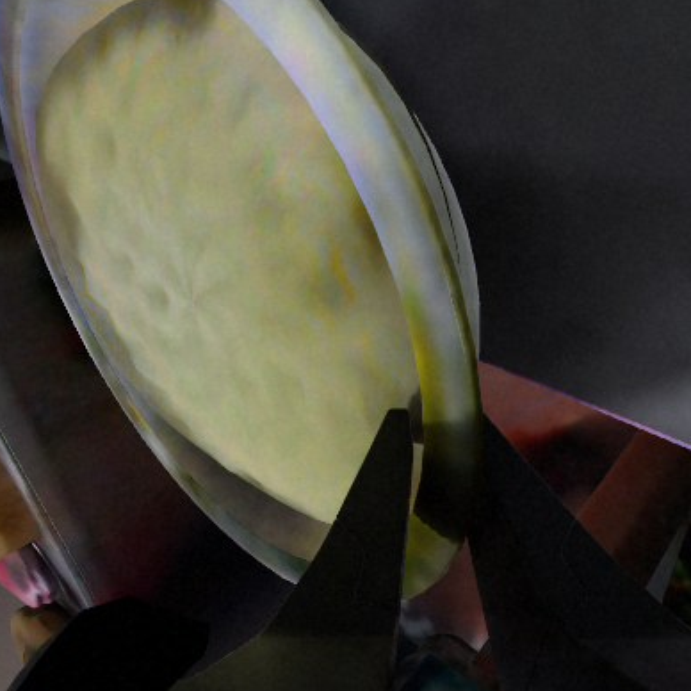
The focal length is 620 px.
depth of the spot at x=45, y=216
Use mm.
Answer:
Depth: 199 mm.
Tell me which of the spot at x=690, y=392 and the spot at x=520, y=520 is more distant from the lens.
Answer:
That would be the spot at x=690, y=392.
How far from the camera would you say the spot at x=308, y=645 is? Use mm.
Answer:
Roughly 69 mm from the viewpoint.
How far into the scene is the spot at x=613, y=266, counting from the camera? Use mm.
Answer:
152 mm, roughly.
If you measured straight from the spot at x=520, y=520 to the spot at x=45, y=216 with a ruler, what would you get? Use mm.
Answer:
approx 175 mm
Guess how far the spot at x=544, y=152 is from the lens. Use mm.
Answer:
Roughly 151 mm.
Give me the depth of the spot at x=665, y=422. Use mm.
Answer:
I'd say 162 mm.
